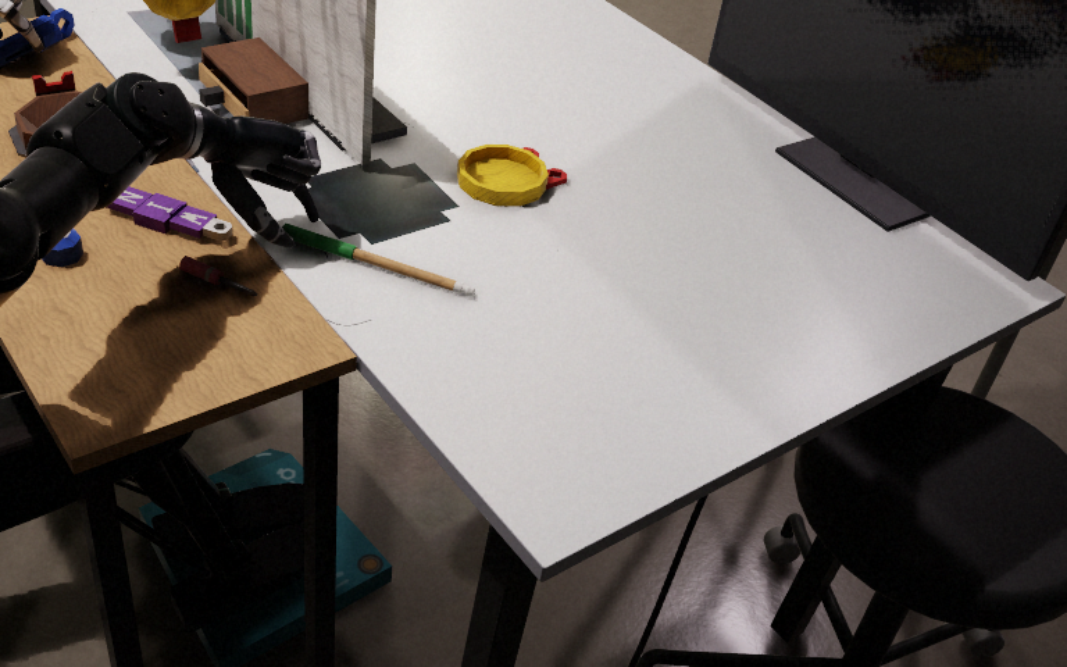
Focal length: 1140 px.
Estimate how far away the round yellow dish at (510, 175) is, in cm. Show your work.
Physical span ≈ 13.5 cm
Opposite edges: (457, 175), (566, 175)
Span in the image = 566 - 457 = 109 px
Distance = focal length · physical span / span in the image = 1140 · 13.5 / 109 = 141.2 cm
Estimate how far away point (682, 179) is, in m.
1.412
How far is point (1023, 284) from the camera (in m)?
1.325
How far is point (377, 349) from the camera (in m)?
1.101
